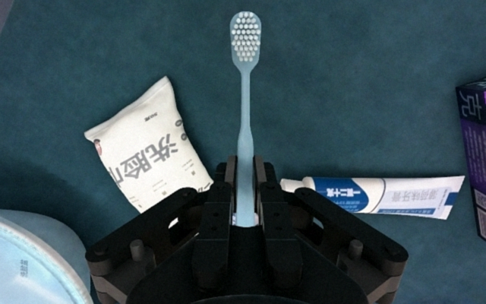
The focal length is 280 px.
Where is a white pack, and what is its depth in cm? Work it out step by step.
Position in the image: (140, 168)
Endpoints: (114, 180), (185, 133)
Size in the image = √((185 − 114)² + (180 − 133)²) = 85 px
Real size ≈ 8.7 cm
Depth = focal length × real size ÷ size in the image = 280 × 8.7 ÷ 85 = 28.7 cm
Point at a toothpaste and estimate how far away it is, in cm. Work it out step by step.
Position in the image: (392, 201)
Endpoints: (383, 178), (383, 213)
Size in the image = 213 − 178 = 35 px
Real size ≈ 3.9 cm
Depth = focal length × real size ÷ size in the image = 280 × 3.9 ÷ 35 = 31.2 cm
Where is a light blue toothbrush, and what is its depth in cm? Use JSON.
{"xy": [246, 47], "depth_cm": 15.1}
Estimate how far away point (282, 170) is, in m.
0.32
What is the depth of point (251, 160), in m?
0.19
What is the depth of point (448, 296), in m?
0.37
